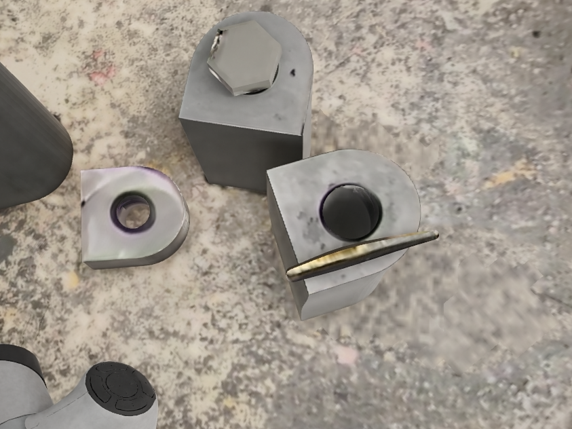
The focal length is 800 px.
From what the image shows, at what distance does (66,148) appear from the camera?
3.754ft

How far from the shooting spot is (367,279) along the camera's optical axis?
2.818 feet

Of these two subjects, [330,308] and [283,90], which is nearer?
[283,90]

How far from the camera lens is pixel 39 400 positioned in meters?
0.750

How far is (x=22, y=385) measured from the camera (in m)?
0.753

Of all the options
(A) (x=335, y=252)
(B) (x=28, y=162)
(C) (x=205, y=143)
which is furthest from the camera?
(B) (x=28, y=162)

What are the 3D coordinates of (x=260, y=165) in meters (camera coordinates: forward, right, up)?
(1.022, -0.032, 0.062)

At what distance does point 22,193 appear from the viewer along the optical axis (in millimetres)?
1113

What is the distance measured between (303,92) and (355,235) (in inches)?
9.66

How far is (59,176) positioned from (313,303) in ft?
1.441

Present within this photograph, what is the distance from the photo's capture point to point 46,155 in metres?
1.077

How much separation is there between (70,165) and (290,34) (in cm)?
44.2

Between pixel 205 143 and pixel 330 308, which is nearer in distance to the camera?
pixel 205 143

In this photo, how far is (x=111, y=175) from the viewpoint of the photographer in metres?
1.106

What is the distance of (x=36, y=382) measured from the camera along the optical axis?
77.1cm

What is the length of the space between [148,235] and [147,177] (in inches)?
3.28

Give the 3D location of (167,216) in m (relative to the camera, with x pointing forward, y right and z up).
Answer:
(1.092, -0.163, -0.003)

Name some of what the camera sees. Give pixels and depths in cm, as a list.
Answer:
- short block (117,196): 109.9 cm
- smaller steel bolt (230,62): 86.2 cm
- dark grey block (17,147): 99.6 cm
